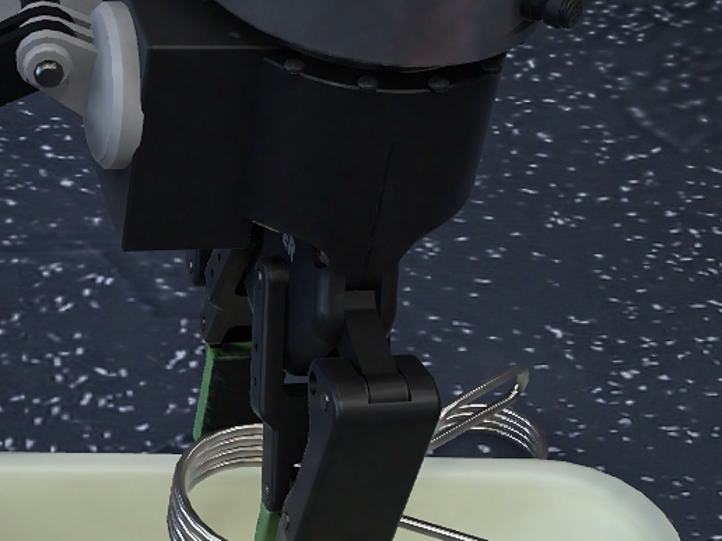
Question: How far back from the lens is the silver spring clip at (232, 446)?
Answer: 0.63 metres

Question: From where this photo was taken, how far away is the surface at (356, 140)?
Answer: 0.49 metres

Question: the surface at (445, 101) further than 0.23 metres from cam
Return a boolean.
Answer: True

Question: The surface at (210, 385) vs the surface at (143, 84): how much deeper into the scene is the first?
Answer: 0.13 metres

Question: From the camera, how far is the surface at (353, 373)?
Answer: 0.51 metres

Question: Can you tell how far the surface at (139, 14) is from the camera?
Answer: 0.49 metres

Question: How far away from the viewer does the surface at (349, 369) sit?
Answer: 0.51 metres

